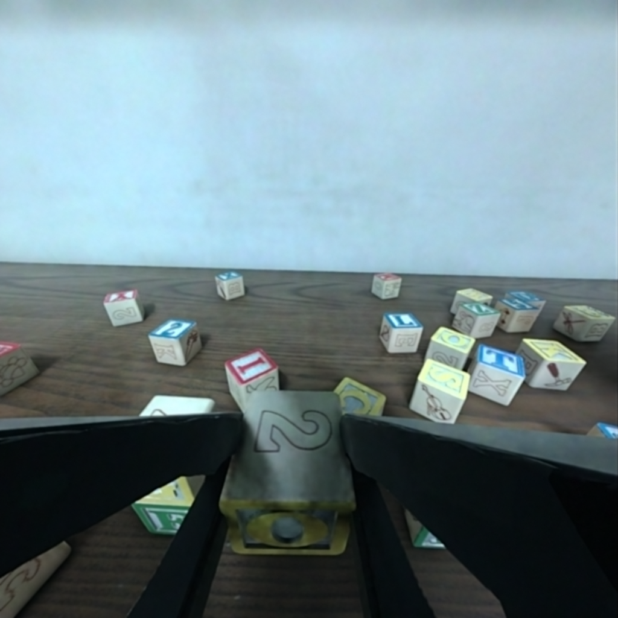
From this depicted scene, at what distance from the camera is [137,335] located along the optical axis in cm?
26.0

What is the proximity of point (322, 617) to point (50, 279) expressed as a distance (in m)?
0.565

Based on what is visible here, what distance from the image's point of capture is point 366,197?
0.404m

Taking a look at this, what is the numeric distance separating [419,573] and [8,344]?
320mm

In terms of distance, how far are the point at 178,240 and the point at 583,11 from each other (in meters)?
0.666

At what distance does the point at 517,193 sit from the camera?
1.295ft

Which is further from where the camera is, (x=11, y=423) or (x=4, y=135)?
(x=4, y=135)

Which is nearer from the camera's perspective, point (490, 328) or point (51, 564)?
point (51, 564)

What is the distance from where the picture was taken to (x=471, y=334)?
0.264 m

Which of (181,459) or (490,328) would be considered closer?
(181,459)

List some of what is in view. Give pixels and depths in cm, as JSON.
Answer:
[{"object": "cube", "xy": [288, 487], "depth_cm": 5.1}]

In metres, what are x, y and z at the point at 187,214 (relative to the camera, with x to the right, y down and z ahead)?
(-0.220, -0.172, 0.426)

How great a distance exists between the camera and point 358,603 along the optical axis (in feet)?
0.315

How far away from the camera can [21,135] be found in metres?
0.377

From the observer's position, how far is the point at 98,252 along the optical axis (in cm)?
46.3

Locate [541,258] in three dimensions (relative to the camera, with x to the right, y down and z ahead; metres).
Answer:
(0.440, -0.096, 0.444)

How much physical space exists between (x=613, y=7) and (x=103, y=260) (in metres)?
0.865

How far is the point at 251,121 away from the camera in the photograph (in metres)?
0.360
